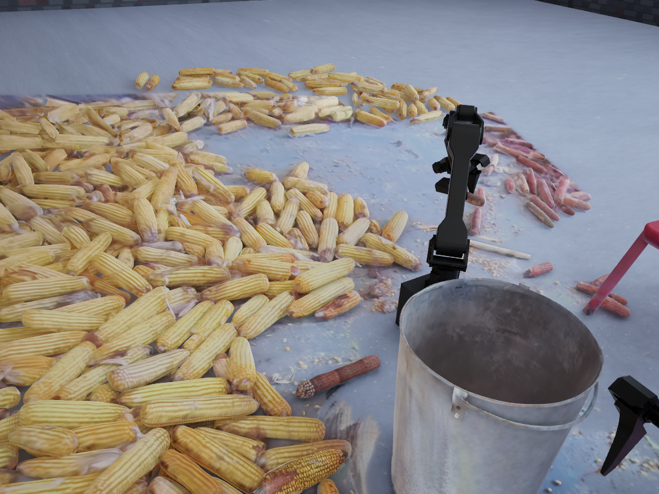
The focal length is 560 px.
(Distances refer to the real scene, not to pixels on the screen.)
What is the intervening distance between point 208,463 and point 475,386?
1.717 ft

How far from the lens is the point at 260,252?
1609mm

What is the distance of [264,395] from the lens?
1158mm

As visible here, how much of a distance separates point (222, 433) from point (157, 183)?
3.481 ft

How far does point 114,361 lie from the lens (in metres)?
1.20

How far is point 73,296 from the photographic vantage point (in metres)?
1.39

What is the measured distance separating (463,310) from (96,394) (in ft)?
2.42

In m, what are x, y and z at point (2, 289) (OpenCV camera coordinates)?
(-0.840, 0.108, 1.449)

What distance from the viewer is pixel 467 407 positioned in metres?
0.75

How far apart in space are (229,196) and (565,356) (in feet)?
3.96

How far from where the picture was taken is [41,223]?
1678 millimetres

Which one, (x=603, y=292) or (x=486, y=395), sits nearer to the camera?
(x=486, y=395)

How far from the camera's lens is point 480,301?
3.323 feet

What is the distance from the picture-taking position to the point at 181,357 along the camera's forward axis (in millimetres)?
1245

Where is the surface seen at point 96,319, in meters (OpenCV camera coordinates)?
(-0.552, 0.171, 1.335)

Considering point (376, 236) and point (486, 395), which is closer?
point (486, 395)

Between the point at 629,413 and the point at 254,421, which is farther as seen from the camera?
the point at 254,421

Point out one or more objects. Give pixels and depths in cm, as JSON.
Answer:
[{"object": "thick ear", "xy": [158, 414], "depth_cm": 104.8}, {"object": "golden ear", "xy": [286, 429], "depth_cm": 108.0}, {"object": "orange ear", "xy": [199, 480], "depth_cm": 93.7}, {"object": "pale yellow corn ear", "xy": [157, 366], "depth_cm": 119.6}, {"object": "long ear", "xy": [239, 468], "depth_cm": 99.4}, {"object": "grey metal bucket", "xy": [513, 401], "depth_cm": 106.8}]
